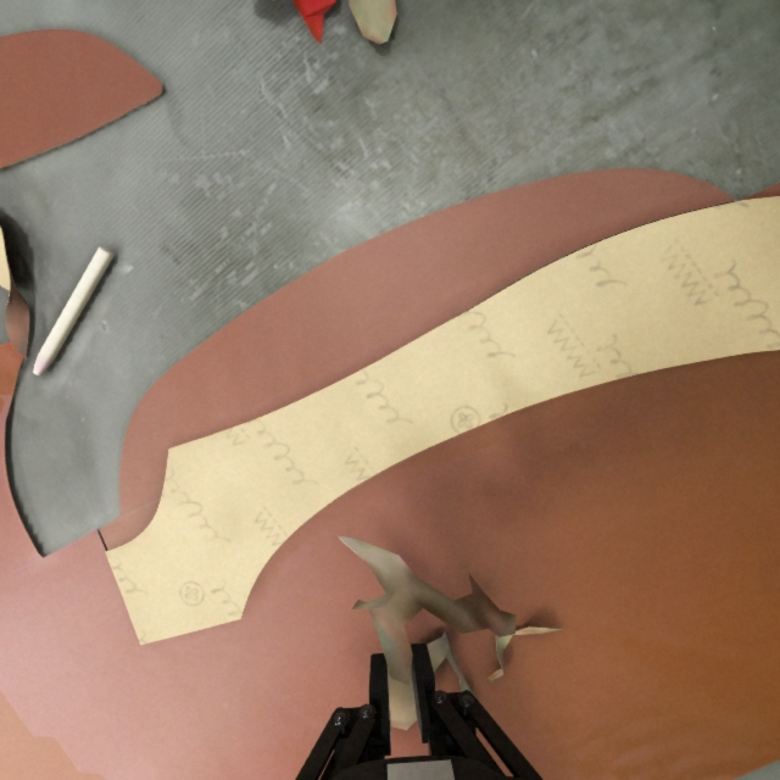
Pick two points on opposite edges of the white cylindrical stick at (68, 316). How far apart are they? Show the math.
True span ~ 9.2 cm
Edges: (36, 374), (107, 249)
Apparent span = sqrt((107 - 36)**2 + (374 - 249)**2) = 144 px
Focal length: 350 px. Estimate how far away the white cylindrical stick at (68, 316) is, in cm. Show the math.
Distance from the camera = focal length * true span / apparent span = 350 * 9.2 / 144 = 22.4 cm
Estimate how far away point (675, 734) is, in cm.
21.2
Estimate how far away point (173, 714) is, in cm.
24.1
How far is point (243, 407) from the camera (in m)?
0.217
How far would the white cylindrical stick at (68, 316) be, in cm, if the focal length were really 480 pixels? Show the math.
Distance from the camera = focal length * true span / apparent span = 480 * 9.2 / 144 = 30.7 cm
